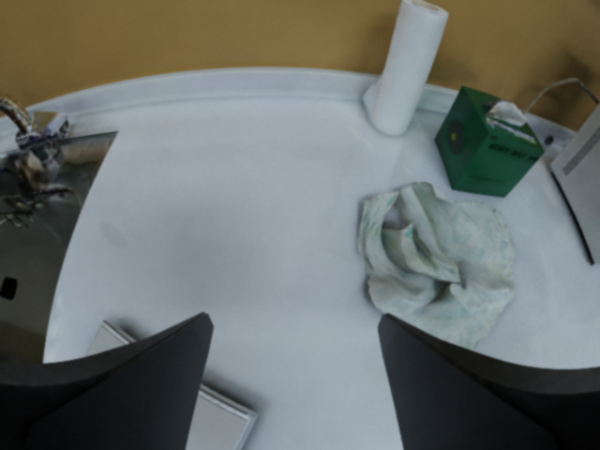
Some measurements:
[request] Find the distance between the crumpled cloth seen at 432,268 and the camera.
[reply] 27 centimeters
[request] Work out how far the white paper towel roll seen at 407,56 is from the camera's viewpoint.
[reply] 30 centimeters
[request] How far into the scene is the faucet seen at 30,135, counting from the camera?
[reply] 32 centimeters
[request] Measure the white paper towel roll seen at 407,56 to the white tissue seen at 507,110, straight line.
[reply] 15 centimeters
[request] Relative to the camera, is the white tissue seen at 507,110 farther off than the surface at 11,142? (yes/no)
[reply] no
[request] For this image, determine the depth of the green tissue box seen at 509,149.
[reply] 29 centimeters
